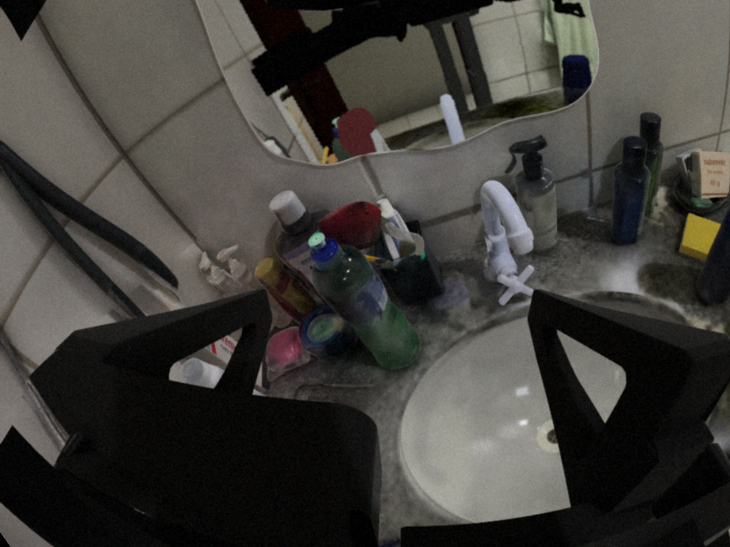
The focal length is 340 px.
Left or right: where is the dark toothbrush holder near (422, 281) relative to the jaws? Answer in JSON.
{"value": "right"}
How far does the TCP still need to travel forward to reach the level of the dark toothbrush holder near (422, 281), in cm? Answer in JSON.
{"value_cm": 28.4}
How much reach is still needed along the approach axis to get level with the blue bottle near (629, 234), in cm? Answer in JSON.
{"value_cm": 26.3}
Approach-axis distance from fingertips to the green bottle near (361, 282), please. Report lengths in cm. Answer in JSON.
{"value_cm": 16.5}
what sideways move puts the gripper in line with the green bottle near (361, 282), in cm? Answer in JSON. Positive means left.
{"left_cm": 3.8}
